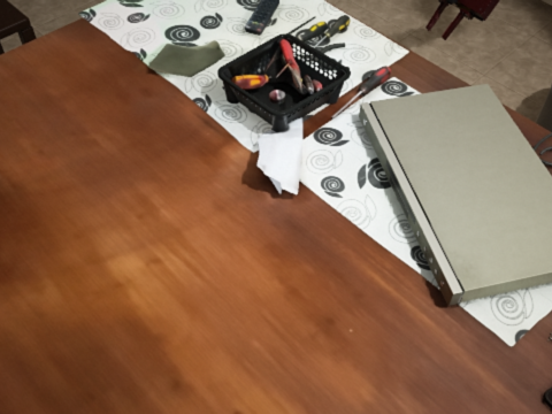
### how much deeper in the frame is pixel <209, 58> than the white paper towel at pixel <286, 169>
Approx. 249 millimeters

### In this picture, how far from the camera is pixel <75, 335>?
Approx. 911 millimeters

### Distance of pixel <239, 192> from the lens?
Approx. 1085 millimeters

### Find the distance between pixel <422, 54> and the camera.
Approx. 2622 millimeters

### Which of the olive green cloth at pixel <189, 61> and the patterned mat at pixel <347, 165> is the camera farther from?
The olive green cloth

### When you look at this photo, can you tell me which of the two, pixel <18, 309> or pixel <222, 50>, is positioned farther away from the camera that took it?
Pixel <222, 50>

